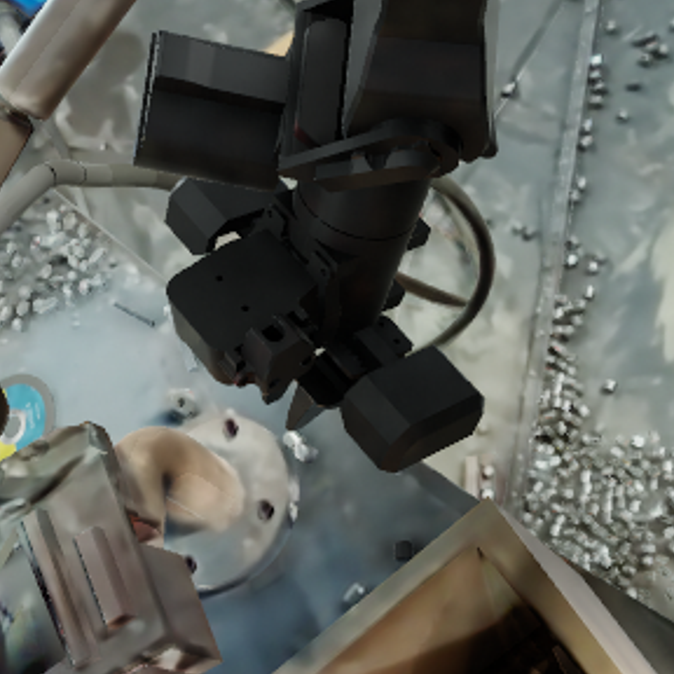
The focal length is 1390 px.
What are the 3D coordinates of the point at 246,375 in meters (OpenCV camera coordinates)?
(-0.039, 0.017, 0.609)

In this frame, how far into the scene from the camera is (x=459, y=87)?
0.504 m

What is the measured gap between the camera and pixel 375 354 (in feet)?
2.144

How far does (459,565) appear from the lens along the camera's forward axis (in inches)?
22.29

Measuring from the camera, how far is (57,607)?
0.588m

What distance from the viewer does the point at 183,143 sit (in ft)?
1.883

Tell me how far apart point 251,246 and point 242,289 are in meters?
0.023

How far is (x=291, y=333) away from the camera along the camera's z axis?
0.599 m

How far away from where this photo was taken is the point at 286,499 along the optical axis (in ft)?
2.490

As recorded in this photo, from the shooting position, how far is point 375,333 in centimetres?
66.3

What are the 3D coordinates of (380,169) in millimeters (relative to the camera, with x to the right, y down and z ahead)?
(17, -63, 535)

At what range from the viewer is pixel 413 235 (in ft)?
2.095

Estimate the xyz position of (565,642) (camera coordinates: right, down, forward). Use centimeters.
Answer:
(8.7, 11.7, 52.3)
